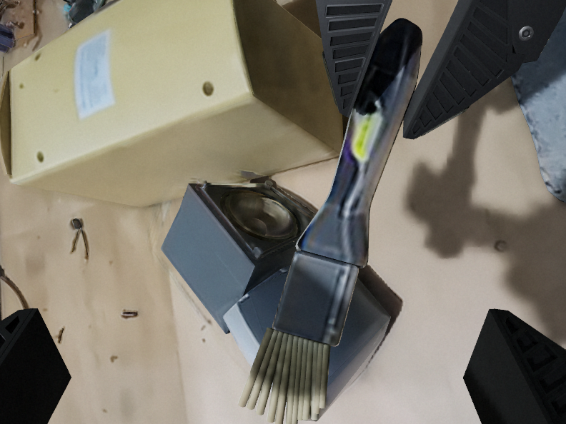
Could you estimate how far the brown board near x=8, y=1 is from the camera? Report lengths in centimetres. About 69.6 cm.
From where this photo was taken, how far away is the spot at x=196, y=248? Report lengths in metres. About 0.351 m.
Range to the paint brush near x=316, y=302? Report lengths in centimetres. About 16.3 cm.
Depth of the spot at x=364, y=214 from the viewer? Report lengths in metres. About 0.173 m.
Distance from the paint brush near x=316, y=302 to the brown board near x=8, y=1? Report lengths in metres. About 0.778 m.
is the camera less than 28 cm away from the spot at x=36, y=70 No.
